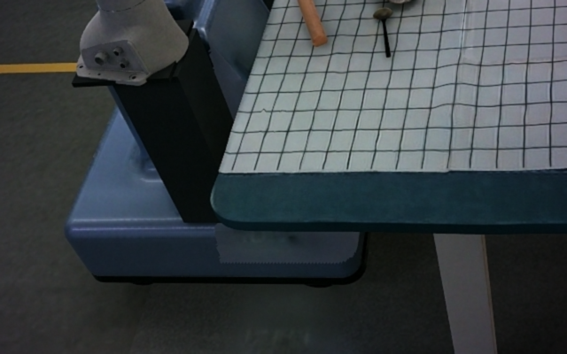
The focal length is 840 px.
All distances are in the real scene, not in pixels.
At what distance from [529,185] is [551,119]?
12.9 centimetres

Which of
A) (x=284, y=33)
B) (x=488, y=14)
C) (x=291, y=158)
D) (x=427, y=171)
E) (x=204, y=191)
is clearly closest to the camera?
(x=427, y=171)

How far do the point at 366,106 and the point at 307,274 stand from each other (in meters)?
0.660

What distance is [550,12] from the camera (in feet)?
4.636

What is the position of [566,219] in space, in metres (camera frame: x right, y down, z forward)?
(0.381, 0.058, 1.129)

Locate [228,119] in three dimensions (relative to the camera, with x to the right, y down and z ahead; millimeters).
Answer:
(-118, -124, 1786)

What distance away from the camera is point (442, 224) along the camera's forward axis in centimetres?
117.6

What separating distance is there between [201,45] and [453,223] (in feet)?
2.315

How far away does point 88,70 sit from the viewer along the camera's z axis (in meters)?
1.604

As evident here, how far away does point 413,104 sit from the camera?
1.348 m

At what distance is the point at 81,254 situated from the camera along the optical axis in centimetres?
203.4

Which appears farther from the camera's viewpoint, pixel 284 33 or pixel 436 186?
pixel 284 33

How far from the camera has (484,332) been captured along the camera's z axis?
5.324 ft

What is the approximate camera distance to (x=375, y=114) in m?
1.352

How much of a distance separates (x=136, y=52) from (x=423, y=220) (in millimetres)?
636

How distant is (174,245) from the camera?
1.934 metres

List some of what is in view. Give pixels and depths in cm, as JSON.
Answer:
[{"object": "brown wooden stick", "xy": [322, 40], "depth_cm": 149.3}, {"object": "spoon", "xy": [384, 13], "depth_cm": 149.7}]

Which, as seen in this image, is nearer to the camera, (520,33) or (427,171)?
(427,171)
